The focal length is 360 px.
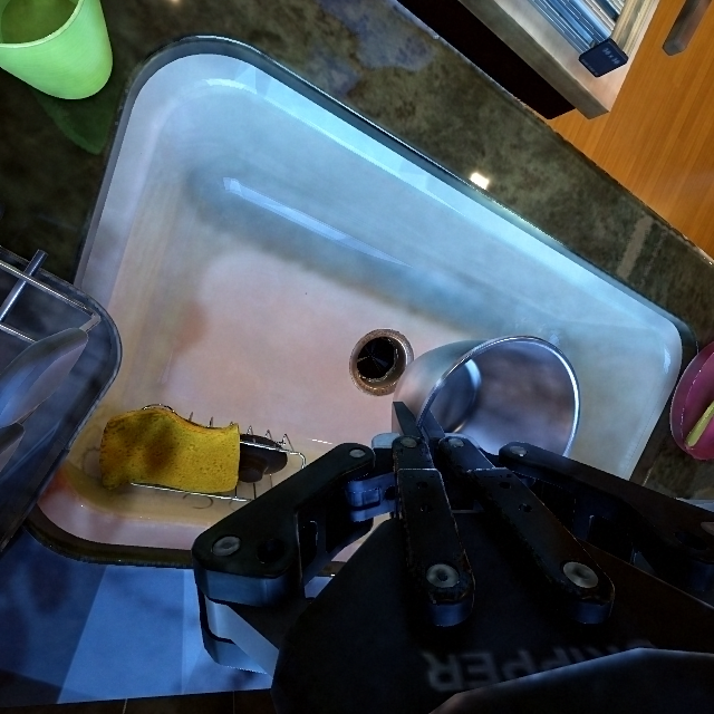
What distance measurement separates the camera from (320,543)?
0.331 feet

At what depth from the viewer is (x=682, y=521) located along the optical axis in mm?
86

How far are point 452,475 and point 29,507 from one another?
0.31 metres

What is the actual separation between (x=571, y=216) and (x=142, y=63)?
0.39m

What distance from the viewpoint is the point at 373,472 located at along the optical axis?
0.12 meters

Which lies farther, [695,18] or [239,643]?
[695,18]

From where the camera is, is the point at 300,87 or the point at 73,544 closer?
the point at 300,87

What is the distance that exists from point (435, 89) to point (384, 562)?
0.35 metres

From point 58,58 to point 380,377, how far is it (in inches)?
21.26

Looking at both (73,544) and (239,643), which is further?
(73,544)

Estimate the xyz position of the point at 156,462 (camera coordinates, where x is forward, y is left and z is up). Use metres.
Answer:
(0.352, 0.194, -0.102)

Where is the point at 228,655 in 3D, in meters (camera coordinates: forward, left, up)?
(0.078, 0.028, -0.064)

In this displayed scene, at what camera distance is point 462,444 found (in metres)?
0.12

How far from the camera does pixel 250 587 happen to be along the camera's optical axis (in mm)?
71

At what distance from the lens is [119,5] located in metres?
0.22

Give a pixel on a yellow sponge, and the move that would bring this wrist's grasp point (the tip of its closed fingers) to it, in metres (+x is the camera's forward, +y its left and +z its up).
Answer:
(128, 444), offset (0.171, 0.237, -0.051)

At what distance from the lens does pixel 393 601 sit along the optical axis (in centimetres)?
6.8

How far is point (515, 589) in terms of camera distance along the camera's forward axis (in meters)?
0.07
